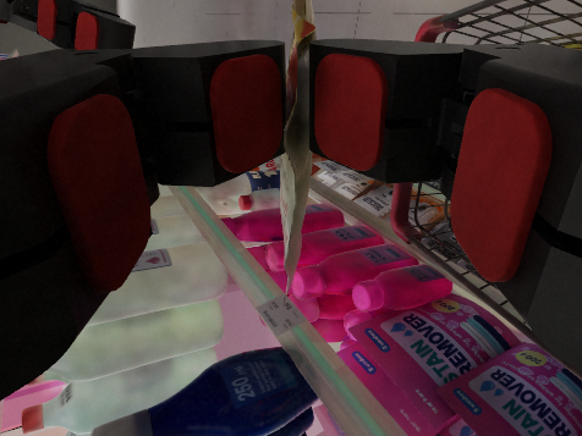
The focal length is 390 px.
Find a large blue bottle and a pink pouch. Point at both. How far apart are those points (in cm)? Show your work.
Large blue bottle: pixel (251, 403), depth ≈ 32.7 cm
Pink pouch: pixel (430, 349), depth ≈ 49.8 cm
Offset in the image plane ≈ 21.0 cm
Depth offset = 49.8 - 32.7 = 17.1 cm
Total distance = sqrt(offset in the image plane^2 + depth offset^2) = sqrt(21.0^2 + 17.1^2) = 27.1 cm
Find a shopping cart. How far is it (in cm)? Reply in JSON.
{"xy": [440, 26], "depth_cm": 52.2}
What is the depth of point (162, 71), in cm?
10.5
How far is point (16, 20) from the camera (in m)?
0.375
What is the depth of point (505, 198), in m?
0.067
